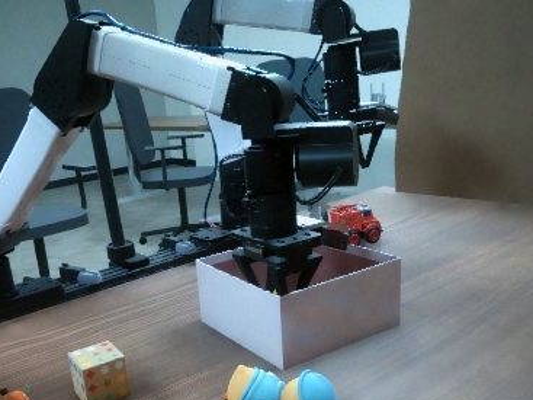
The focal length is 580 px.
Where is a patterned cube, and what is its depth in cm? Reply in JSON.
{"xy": [99, 387], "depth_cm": 62.5}
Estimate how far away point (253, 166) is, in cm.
66.0
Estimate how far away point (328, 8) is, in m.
0.96
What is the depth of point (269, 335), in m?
0.67
